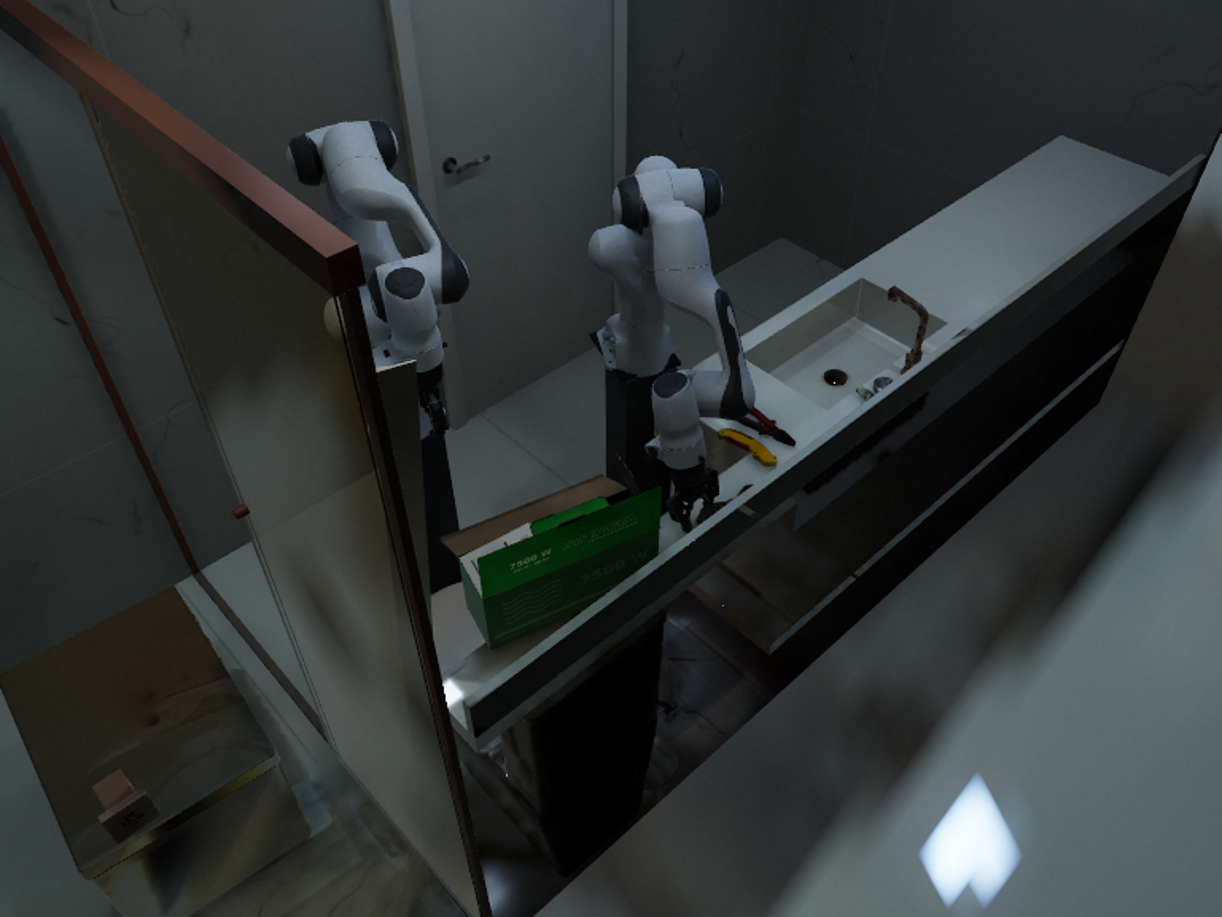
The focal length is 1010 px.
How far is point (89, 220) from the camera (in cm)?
241.5
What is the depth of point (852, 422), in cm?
224.8
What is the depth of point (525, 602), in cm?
189.5
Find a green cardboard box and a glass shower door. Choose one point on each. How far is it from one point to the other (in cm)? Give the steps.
Green cardboard box: at (576, 543), depth ≈ 185.1 cm
Glass shower door: at (311, 244), depth ≈ 105.6 cm
Difference in the image plane ≈ 45.7 cm
Depth difference = 185.1 - 105.6 = 79.5 cm
Total distance = √(difference in the image plane² + depth difference²) = √(45.7² + 79.5²) = 91.7 cm
